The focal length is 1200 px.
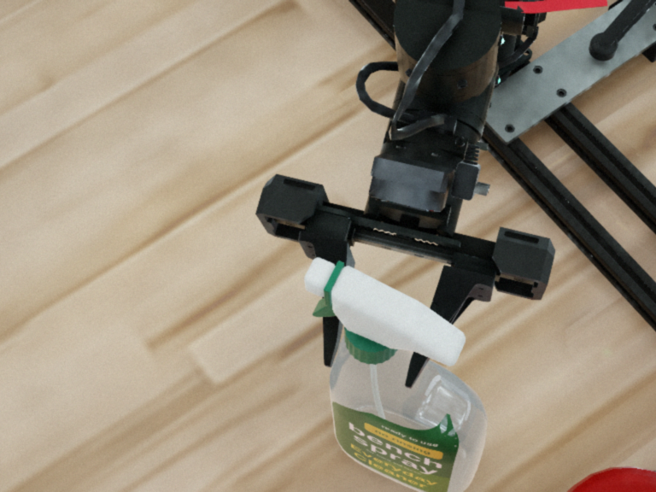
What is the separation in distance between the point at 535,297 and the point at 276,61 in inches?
16.53

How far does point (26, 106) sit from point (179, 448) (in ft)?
1.127

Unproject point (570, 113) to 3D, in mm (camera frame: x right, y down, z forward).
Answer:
(201, -111, 1008)

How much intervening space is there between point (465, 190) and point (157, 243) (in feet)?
1.297

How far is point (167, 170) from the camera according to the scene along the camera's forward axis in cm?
101.3

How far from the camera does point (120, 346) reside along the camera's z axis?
94.3 cm

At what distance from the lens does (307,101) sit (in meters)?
1.039

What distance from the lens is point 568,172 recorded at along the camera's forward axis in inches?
39.43

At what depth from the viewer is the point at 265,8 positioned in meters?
1.085

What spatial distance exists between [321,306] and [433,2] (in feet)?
0.575

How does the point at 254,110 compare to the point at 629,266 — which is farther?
the point at 254,110

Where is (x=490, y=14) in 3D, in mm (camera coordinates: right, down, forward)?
(86, -122, 638)

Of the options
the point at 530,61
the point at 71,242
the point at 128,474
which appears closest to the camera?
the point at 128,474

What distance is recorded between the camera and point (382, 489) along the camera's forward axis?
0.888 metres

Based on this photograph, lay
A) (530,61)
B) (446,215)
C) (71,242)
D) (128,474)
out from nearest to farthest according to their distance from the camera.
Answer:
(446,215) < (128,474) < (71,242) < (530,61)

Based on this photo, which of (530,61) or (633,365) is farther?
(530,61)

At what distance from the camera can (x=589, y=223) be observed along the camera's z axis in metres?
0.958

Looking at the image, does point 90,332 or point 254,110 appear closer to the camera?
point 90,332

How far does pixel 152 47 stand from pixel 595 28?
0.387 m

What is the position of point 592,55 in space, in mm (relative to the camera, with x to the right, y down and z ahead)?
(222, -160, 1017)

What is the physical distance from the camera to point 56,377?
0.933 metres

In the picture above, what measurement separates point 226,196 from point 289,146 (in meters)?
0.071

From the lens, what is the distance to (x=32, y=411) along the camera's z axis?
92.1 cm
